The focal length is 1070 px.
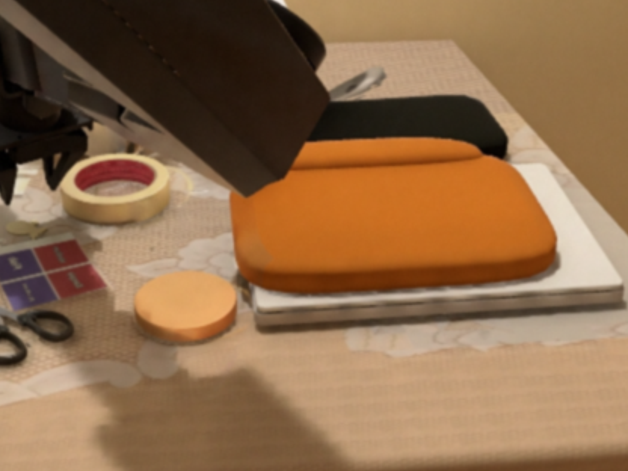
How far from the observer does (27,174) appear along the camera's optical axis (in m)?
1.144

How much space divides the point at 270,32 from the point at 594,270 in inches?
19.12

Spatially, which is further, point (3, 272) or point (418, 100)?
point (418, 100)

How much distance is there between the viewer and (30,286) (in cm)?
96.4

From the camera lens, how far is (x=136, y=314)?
91.3 centimetres

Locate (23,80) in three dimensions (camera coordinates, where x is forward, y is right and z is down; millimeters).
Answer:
(864, -233, -124)

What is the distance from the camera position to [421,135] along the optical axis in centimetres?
117.3

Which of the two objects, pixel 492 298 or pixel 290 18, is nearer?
pixel 290 18

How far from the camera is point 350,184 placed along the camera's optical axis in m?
1.020

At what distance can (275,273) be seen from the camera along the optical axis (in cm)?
91.1

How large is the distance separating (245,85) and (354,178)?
1.494ft

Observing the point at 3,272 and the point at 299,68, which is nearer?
the point at 299,68

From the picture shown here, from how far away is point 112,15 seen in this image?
46.0 centimetres

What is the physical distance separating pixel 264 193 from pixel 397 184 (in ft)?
0.418

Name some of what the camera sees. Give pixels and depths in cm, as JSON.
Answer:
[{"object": "round coaster", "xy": [183, 302], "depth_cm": 92.2}, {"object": "masking tape roll", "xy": [121, 166], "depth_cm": 113.0}, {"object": "white rectangular slab", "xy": [563, 284], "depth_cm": 93.6}]

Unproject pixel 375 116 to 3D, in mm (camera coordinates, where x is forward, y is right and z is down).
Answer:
(1212, 69, -134)

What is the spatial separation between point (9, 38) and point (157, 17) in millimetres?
416

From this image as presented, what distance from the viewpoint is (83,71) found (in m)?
0.532
